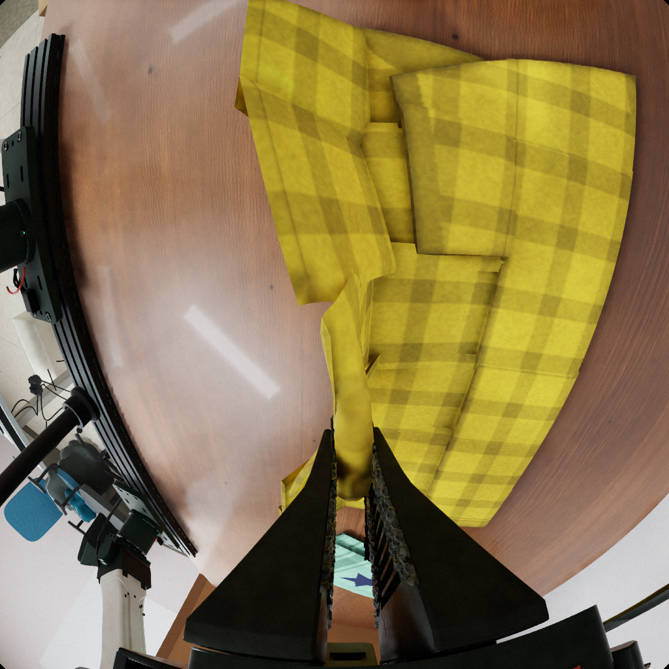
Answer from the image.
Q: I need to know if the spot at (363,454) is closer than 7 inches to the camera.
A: Yes.
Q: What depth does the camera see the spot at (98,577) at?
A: 11.7 inches.
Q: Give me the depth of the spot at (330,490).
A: 2.8 inches.
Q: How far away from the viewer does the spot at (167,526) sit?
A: 18.9 inches.
